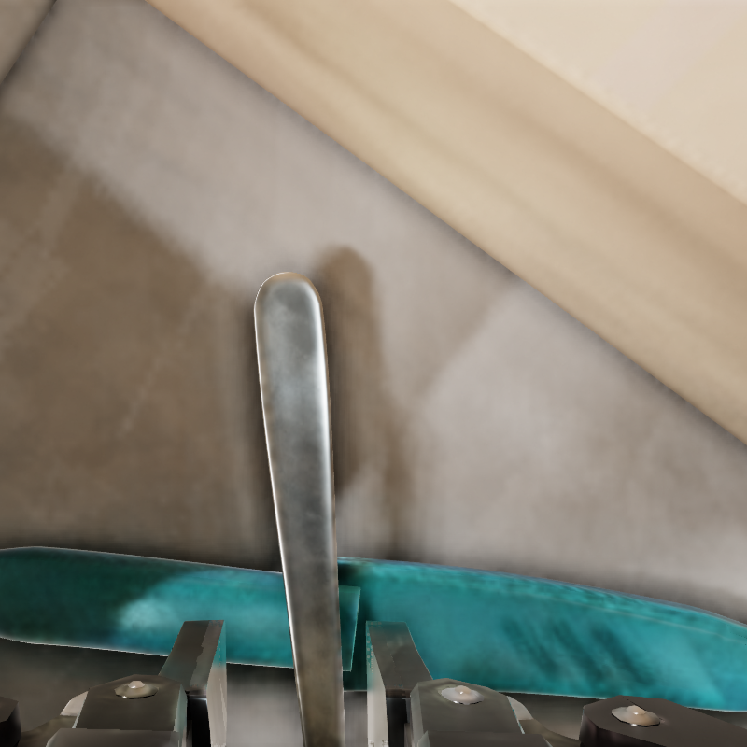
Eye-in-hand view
[request] What lateral offset separates the spot at pixel 41,436 from the gripper's fingertips?
[reply] Left by 5 centimeters
[request] For a student exercise: find the displacement, in the gripper frame, from the fingertips to the spot at pixel 174,48.
[reply] Left by 2 centimeters, then up by 12 centimeters, then forward by 2 centimeters
[request] What three-part shift, in the hand's frame, reaches the spot at pixel 331,565?
[reply] Right by 1 centimeter, then up by 2 centimeters, then forward by 1 centimeter
[request] Distance the end effector must still advance to come level with the spot at pixel 41,436?
[reply] About 3 centimeters
[request] How much higher or lower than the tool line is the spot at pixel 41,436, as seen by the wrist camera?
[reply] Up by 4 centimeters
